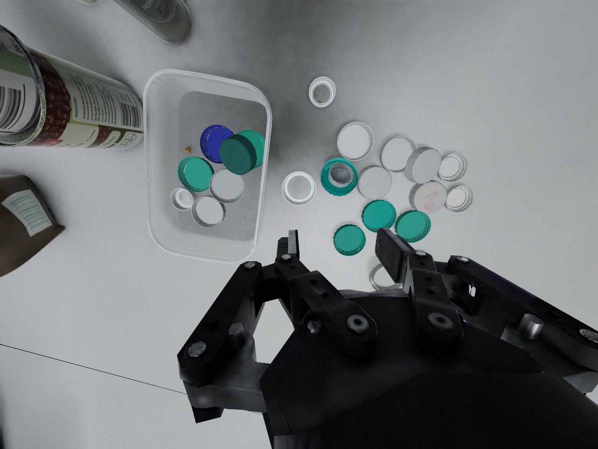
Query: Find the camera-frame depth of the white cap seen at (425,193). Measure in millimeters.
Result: 264
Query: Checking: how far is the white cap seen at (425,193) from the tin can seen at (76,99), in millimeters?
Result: 341
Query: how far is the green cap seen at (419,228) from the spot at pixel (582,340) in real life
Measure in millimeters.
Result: 228
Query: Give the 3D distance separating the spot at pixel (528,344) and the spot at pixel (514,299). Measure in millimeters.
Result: 17
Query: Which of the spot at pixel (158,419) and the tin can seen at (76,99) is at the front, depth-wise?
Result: tin can seen at (76,99)
